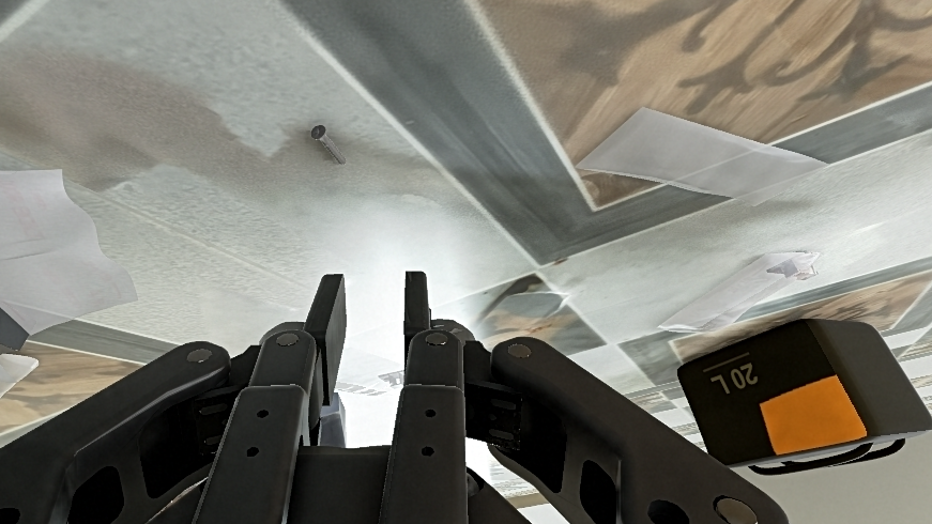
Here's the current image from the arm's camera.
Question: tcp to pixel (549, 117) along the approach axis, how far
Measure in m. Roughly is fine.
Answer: roughly 0.08m

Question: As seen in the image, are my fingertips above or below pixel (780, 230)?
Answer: below

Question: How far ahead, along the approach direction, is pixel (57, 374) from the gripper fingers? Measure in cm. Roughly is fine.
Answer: roughly 20cm

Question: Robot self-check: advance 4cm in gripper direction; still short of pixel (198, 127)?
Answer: yep

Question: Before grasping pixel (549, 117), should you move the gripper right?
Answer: yep

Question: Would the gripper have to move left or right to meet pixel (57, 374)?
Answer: left

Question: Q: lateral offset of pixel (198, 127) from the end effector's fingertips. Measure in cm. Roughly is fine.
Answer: left by 7cm

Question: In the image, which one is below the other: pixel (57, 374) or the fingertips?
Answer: pixel (57, 374)

